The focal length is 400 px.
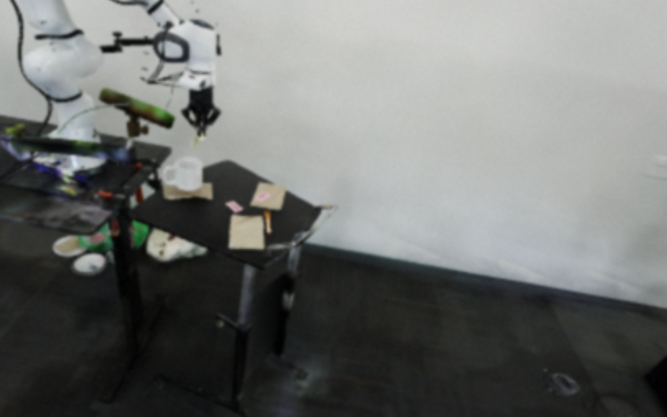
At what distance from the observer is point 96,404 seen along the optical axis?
66.88 inches

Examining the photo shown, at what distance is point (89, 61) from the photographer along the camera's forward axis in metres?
1.212

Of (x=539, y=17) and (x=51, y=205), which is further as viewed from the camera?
(x=539, y=17)

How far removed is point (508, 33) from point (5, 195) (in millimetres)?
2122

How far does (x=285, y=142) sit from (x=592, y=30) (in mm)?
1567

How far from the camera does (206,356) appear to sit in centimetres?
198.3

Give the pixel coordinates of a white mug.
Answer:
[190, 182]

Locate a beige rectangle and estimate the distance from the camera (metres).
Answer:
[241,234], 1.264 metres

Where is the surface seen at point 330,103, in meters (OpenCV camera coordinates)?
(-0.020, -0.559, 2.146)

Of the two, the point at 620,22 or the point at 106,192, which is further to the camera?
the point at 620,22

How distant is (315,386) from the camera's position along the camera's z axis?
1.971 meters

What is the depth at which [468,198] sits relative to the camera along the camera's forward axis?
8.014 feet

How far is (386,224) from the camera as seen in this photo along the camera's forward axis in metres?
2.576

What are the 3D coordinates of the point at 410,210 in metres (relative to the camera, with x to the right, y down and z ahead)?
(0.470, 0.010, 2.506)

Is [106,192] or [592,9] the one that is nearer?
[106,192]

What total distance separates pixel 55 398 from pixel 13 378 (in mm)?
221

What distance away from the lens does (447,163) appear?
7.613 ft

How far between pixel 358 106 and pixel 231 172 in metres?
0.881

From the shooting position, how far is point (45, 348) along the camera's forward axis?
1.852 m
